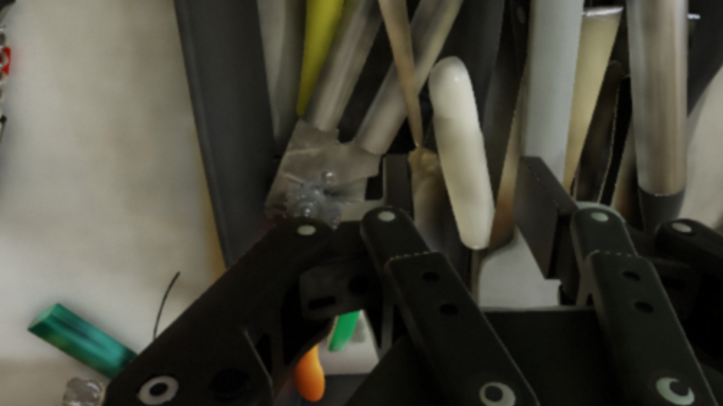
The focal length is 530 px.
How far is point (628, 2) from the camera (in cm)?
21.5
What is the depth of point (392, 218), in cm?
12.3
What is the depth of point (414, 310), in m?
0.089
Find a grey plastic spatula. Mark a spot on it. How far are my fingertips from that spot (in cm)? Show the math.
Where the fingertips would meet: at (460, 182), depth: about 17.3 cm
Grey plastic spatula: at (549, 52), depth: about 21.4 cm
Forward = object depth - fingertip depth = 21.4 - 17.3 = 4.1 cm
Right of the fingertips: about 4.0 cm
Down from the fingertips: about -5.0 cm
Total distance = sqrt(forward^2 + right^2 + down^2) = sqrt(4.1^2 + 4.0^2 + (-5.0)^2) = 7.6 cm
